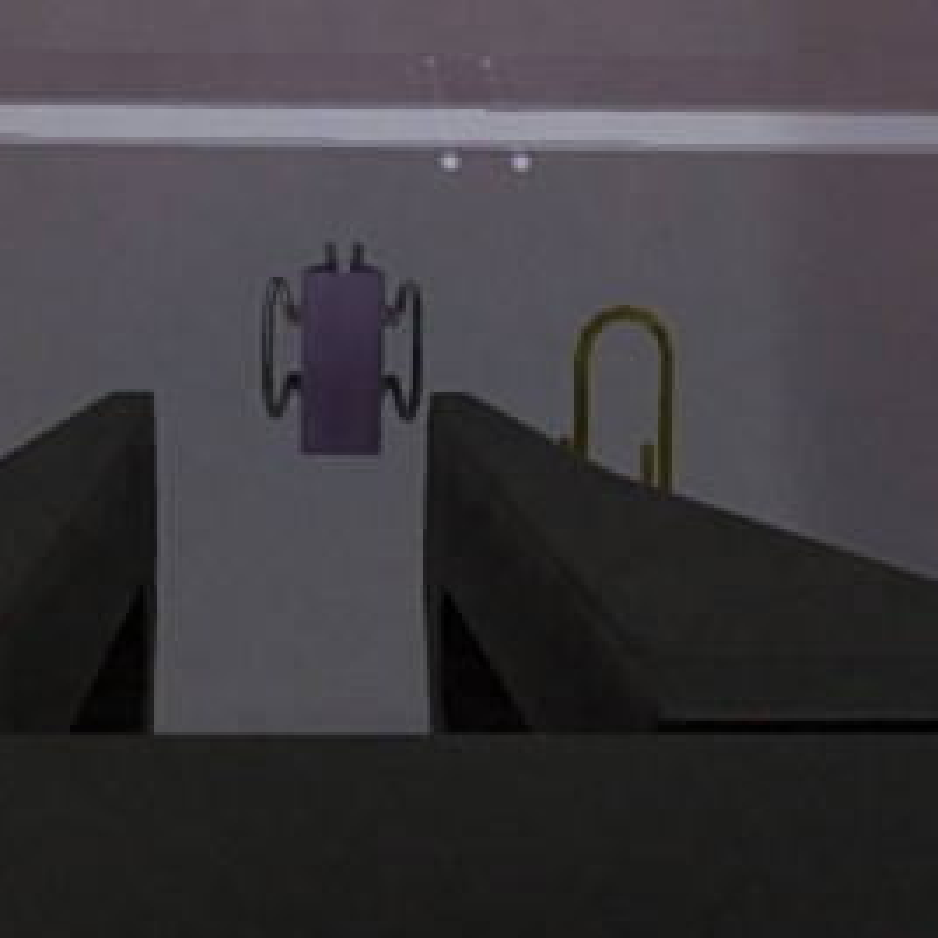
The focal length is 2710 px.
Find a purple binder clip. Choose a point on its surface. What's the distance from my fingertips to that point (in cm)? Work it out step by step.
Where the fingertips would meet: at (291, 481), depth ≈ 17.5 cm
Purple binder clip: at (355, 337), depth ≈ 19.3 cm
Ahead = object depth - fingertip depth = 19.3 - 17.5 = 1.8 cm
Right of the fingertips ≈ 0.5 cm
Down from the fingertips ≈ -0.8 cm
Total distance = √(ahead² + right² + down²) = √(1.8² + 0.5² + (-0.8)²) = 2.0 cm
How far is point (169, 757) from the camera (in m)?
0.09
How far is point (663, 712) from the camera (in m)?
0.10
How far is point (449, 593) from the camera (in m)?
0.15
